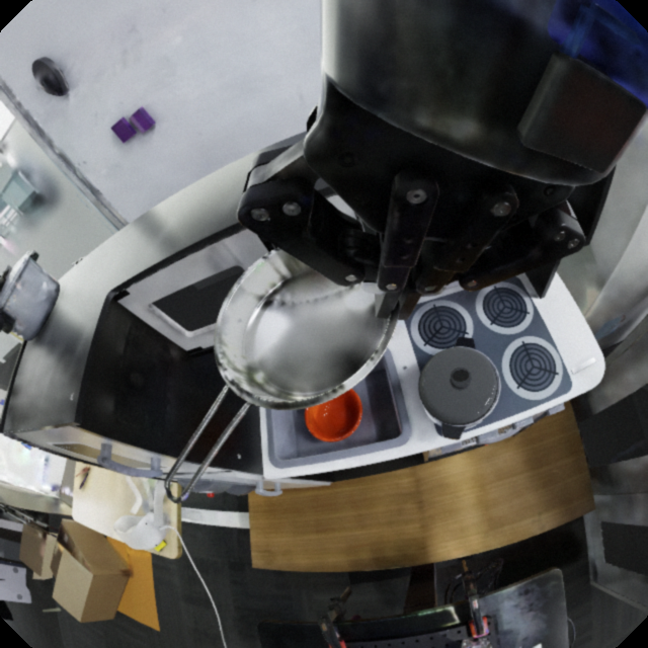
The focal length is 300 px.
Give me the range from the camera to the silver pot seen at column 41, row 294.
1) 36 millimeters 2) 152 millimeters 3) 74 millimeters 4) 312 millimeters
4

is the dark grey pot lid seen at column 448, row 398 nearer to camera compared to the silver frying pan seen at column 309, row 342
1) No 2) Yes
1

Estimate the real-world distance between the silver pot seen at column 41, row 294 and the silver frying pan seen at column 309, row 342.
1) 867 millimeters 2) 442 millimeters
2

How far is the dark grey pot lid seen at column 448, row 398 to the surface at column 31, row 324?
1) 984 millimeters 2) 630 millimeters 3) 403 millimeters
2

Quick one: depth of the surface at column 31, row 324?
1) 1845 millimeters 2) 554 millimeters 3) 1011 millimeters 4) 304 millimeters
4

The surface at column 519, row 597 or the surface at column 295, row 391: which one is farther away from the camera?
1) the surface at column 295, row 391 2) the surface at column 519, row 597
2

